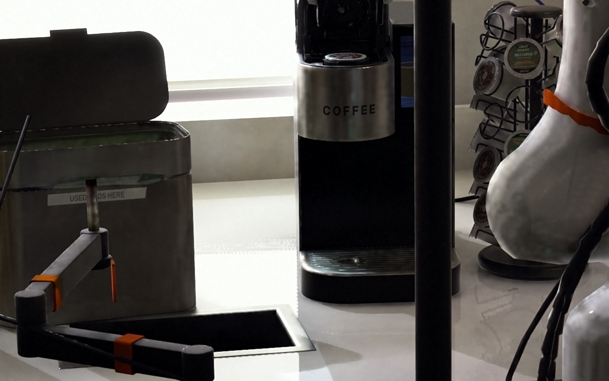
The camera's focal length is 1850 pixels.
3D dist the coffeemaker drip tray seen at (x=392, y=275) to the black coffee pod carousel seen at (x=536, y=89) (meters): 0.30
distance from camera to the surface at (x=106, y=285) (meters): 2.22
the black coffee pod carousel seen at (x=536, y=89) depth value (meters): 2.32
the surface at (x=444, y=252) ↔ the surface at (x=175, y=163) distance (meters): 0.90
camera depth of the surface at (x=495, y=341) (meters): 2.13
